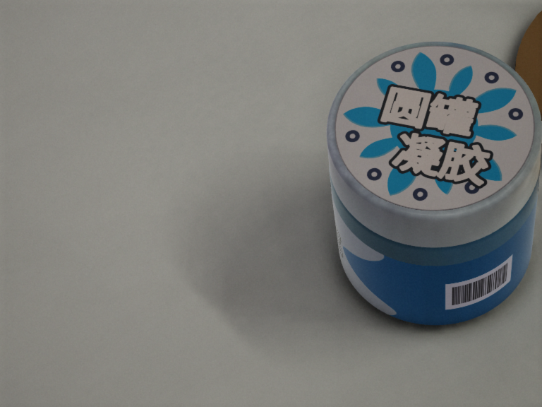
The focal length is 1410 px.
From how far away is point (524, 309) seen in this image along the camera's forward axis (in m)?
0.460

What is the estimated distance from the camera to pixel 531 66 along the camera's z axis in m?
0.502

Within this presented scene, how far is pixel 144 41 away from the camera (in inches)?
21.04

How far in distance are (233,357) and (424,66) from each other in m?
0.115

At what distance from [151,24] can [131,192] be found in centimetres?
7.5

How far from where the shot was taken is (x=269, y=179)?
49.7cm

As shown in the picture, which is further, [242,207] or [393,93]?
[242,207]

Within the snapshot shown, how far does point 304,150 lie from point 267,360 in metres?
0.082

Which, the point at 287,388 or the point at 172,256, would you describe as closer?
the point at 287,388

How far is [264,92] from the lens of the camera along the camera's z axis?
1.694 feet

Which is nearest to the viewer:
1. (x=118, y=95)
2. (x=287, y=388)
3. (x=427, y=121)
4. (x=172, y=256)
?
(x=427, y=121)

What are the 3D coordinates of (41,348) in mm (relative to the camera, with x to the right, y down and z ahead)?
(-77, 49, 471)

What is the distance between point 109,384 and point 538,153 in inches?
6.27

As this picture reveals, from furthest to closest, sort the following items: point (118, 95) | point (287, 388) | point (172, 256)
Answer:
point (118, 95) → point (172, 256) → point (287, 388)

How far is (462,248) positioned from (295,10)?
155 mm

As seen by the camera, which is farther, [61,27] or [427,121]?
[61,27]

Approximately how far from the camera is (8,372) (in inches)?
18.43

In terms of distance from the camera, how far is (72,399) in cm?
46.1

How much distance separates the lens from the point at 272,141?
505mm

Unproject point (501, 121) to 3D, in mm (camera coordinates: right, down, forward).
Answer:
(68, -24, 414)

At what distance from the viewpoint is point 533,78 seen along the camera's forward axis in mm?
500

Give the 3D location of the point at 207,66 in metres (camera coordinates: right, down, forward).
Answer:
(-0.024, -0.051, 0.525)

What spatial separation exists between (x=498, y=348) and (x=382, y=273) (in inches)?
1.93
